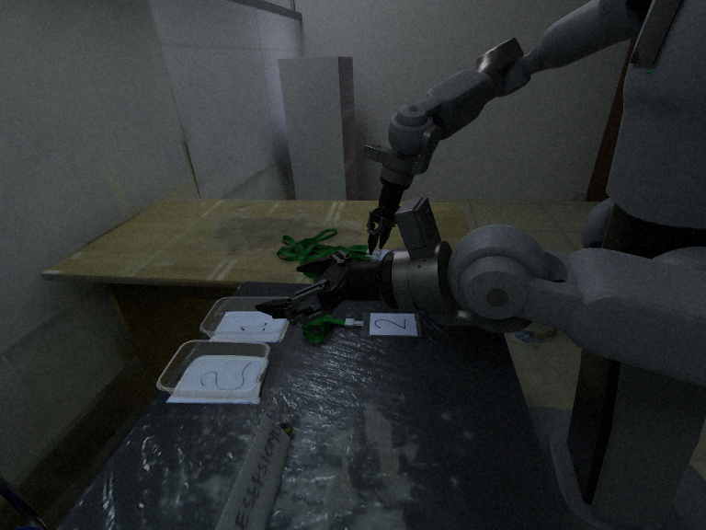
Straight-line distance, the white badge at [381, 320] to the paper desk sign at [251, 489]: 398 mm.
Between the clear plastic tray at [239, 364] and the paper desk sign, the one that lies farther from the camera is the clear plastic tray.
The longest side of the clear plastic tray at [239, 364] is approximately 171 mm.
